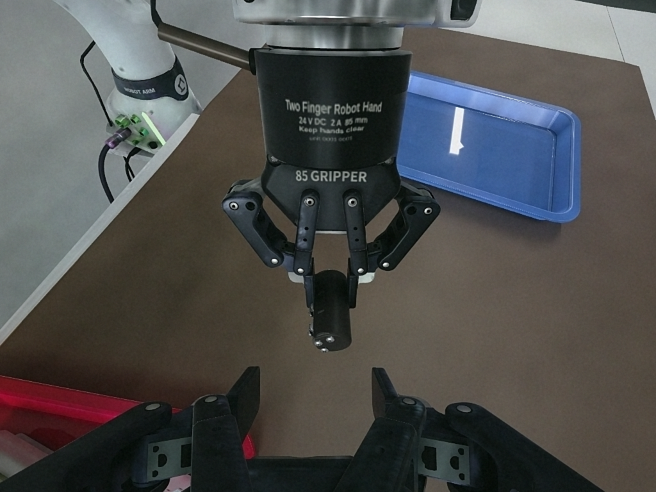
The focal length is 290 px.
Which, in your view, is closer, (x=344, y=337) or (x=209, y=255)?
(x=344, y=337)

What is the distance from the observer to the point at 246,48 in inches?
61.37

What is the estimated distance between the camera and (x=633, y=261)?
0.401m

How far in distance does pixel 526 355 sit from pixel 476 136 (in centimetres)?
36.6

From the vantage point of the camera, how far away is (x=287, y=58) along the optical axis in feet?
0.381

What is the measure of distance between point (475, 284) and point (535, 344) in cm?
9.3

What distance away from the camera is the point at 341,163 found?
5.38 inches

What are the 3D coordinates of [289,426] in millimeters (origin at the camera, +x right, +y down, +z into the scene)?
(-40, 190, 309)

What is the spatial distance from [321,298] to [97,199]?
1.134 metres

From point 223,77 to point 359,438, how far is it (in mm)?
1643

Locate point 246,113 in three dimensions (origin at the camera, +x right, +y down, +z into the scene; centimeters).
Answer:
(-15.1, -24.7, 54.6)

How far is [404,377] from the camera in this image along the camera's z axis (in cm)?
33.2

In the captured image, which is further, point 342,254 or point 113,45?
point 113,45

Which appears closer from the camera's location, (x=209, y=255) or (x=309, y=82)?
(x=309, y=82)

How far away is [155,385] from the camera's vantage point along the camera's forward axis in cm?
32.8

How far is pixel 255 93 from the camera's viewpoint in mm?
575

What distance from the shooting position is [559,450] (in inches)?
11.77
